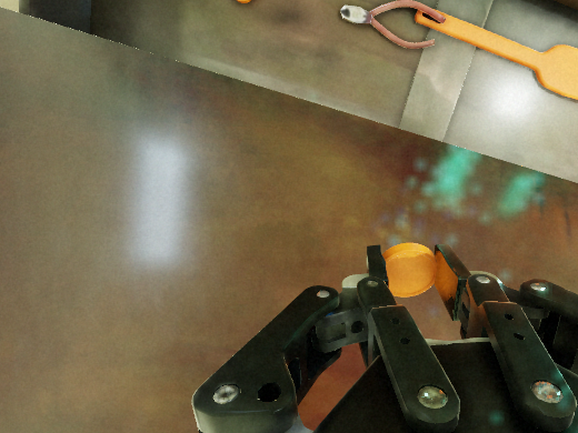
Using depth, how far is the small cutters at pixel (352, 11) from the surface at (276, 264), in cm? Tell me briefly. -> Roughly 34.1 centimeters.
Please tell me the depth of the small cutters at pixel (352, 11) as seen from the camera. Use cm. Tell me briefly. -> Looks like 41.6 centimeters.
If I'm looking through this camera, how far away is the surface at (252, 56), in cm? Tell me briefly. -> Somewhere near 46.3 centimeters.
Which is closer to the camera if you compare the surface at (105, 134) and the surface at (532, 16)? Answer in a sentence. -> The surface at (105, 134) is nearer.
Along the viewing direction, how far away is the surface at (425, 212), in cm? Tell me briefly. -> 27.8 centimeters from the camera.
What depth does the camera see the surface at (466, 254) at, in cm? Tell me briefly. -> 25.8 centimeters from the camera.
